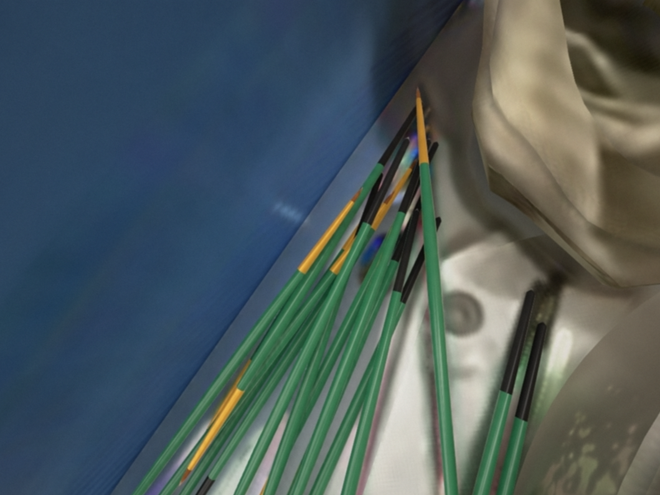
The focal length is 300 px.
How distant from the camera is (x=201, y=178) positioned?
0.075 meters

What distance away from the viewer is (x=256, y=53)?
0.228ft

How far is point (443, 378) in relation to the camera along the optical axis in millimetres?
84

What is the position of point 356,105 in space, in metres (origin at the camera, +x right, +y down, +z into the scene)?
(0.011, -0.055, 0.117)

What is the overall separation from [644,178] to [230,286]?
0.116 m

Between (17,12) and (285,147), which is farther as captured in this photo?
(285,147)

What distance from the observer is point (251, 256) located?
0.112 metres

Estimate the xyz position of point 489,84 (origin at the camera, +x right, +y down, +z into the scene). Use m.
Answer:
(0.043, -0.044, 0.078)

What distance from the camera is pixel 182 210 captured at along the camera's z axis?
0.076 m

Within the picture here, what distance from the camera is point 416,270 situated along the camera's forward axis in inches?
4.24

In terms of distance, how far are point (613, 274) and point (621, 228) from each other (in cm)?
1.1

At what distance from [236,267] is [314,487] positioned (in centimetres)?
7.4

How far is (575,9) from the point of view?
0.266 ft

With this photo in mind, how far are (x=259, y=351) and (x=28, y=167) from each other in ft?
0.241

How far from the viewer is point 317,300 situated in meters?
0.107

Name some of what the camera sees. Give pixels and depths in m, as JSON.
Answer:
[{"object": "green rod", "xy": [441, 398], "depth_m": 0.083}]

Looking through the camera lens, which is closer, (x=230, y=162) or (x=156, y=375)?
(x=230, y=162)

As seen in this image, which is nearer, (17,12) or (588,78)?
(17,12)
